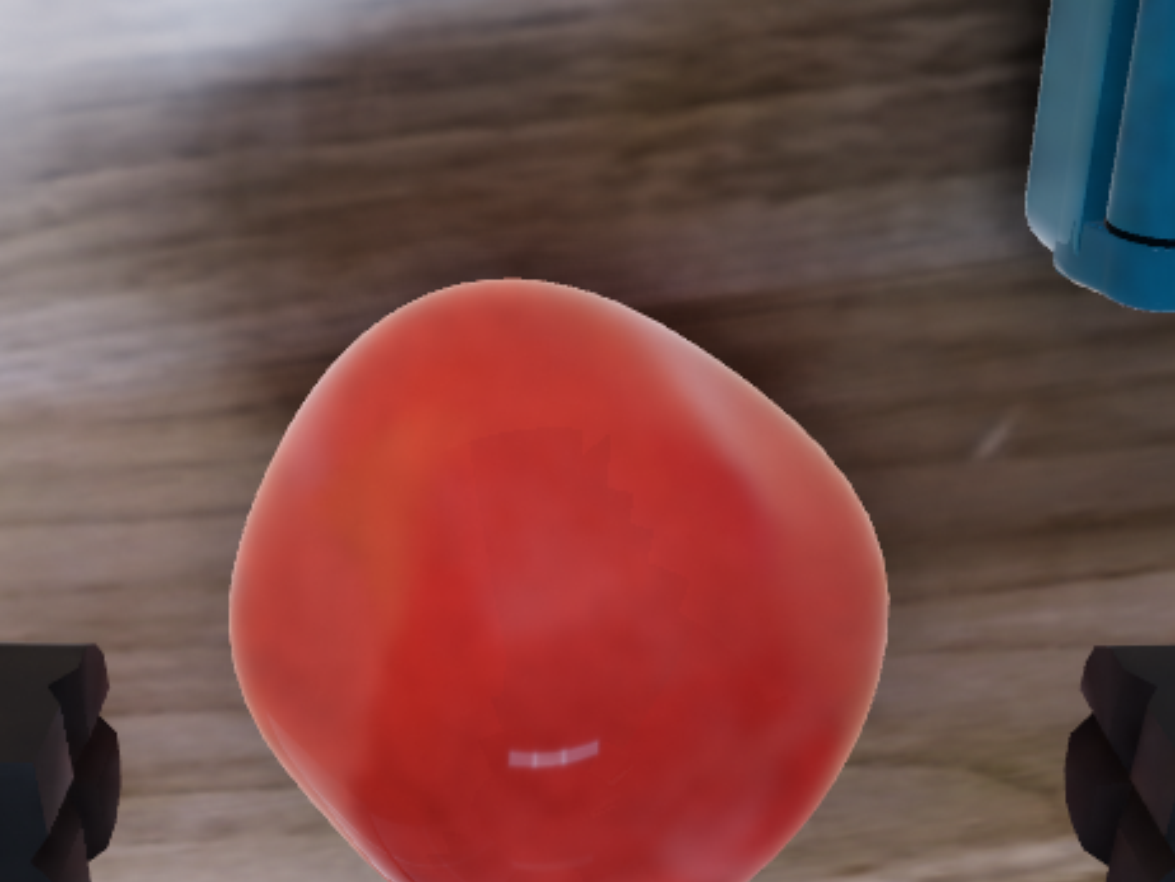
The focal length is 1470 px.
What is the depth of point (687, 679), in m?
0.11
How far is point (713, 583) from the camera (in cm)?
10.8
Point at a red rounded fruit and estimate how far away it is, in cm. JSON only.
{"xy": [481, 667], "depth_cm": 10.7}
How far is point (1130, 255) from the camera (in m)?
0.13
